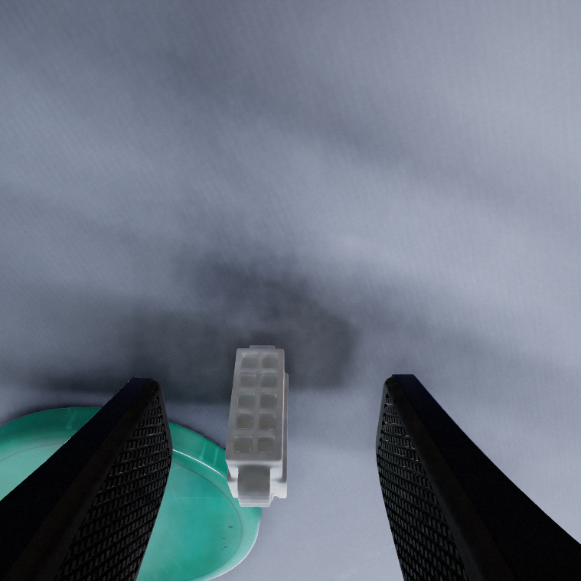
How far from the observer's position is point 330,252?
0.270 ft

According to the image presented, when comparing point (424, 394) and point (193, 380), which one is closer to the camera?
point (424, 394)

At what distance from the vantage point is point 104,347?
96mm

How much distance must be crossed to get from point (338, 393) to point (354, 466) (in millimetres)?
31

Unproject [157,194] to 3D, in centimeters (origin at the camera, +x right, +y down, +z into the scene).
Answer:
(-2.5, -1.8, 7.6)

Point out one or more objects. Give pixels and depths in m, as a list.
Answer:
- white connector [267, 415]: 0.077 m

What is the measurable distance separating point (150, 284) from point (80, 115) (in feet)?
0.111

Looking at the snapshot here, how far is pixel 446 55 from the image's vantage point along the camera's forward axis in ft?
0.209

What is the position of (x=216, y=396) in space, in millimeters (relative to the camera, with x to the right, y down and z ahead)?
(-19, 27, 104)

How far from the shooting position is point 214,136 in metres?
0.070

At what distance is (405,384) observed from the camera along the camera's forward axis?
0.248ft

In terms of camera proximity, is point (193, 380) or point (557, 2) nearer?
point (557, 2)

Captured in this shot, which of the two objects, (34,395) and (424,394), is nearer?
(424,394)

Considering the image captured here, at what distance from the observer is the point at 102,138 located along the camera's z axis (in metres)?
0.071

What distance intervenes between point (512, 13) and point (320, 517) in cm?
13.8

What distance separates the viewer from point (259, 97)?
6.7 centimetres

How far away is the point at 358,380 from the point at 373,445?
26mm

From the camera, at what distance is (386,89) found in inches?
2.61
